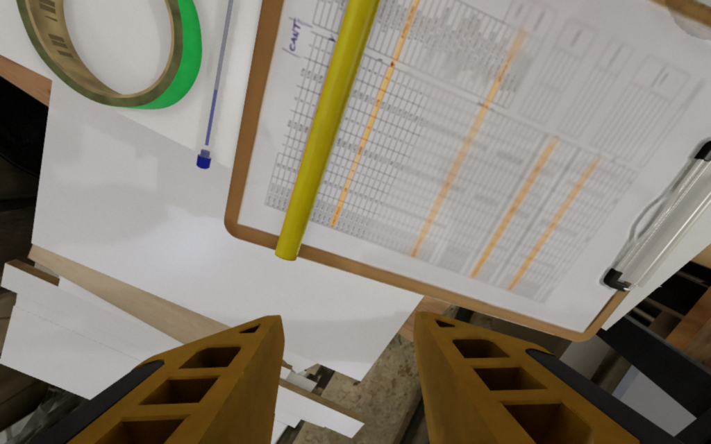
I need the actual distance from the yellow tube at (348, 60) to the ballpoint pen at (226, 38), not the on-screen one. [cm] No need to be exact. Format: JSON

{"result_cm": 7}

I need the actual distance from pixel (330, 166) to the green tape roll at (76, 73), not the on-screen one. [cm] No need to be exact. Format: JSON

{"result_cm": 16}

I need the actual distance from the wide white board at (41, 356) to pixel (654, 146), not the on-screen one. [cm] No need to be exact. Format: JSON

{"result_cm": 108}

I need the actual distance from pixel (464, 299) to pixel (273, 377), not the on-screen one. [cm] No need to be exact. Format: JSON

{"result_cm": 18}

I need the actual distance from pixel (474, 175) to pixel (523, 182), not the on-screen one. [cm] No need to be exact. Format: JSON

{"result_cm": 3}

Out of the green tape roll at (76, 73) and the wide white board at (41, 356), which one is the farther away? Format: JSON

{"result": "wide white board"}

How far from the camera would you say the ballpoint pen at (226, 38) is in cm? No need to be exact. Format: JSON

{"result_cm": 15}

